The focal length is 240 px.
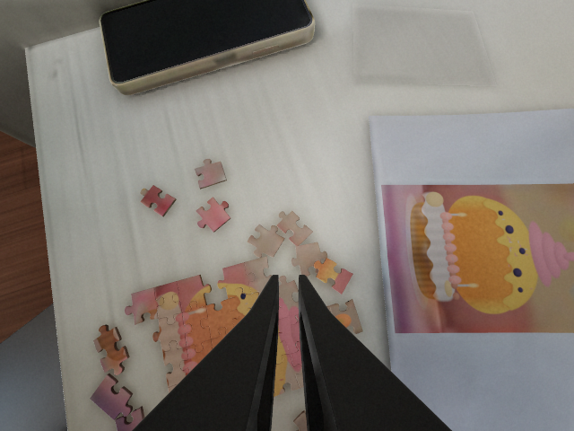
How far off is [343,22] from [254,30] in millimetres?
78

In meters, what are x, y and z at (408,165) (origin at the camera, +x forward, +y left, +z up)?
(0.171, -0.087, 0.035)

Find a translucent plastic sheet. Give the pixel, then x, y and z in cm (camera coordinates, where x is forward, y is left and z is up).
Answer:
(417,59), at (19.2, -10.5, 12.5)

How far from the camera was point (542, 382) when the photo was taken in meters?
0.14

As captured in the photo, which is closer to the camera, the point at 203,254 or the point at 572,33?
the point at 203,254

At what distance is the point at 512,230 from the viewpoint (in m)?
0.16

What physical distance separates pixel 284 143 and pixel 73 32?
213mm

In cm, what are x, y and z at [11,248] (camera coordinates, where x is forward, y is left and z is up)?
(88.7, 102.2, -12.1)

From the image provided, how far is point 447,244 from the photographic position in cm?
15.9

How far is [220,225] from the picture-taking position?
0.17 meters

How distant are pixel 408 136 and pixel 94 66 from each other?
260mm

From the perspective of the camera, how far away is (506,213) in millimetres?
163

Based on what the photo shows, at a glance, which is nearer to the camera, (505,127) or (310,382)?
(310,382)

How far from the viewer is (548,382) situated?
0.14 m

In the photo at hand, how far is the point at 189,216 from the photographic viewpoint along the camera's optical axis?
170 millimetres

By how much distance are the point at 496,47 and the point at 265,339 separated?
0.915 ft

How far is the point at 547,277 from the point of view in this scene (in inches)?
6.05
